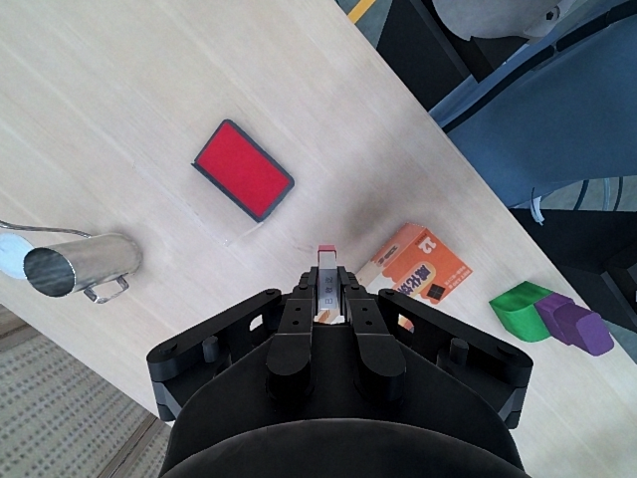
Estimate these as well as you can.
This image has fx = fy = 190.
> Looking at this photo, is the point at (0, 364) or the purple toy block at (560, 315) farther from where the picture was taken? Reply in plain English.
I think the point at (0, 364).
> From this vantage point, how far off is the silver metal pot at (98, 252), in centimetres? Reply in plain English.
Looks like 24.7 cm.
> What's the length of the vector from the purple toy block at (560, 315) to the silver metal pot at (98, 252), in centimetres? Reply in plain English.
59.8 cm
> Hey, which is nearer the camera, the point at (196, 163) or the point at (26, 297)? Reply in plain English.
I'd say the point at (196, 163).
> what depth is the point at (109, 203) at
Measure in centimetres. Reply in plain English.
Roughly 28.4 cm.
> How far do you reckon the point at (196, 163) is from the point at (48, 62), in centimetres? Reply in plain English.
Roughly 23.3 cm.
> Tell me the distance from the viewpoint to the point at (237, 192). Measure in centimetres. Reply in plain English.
The depth is 26.5 cm.
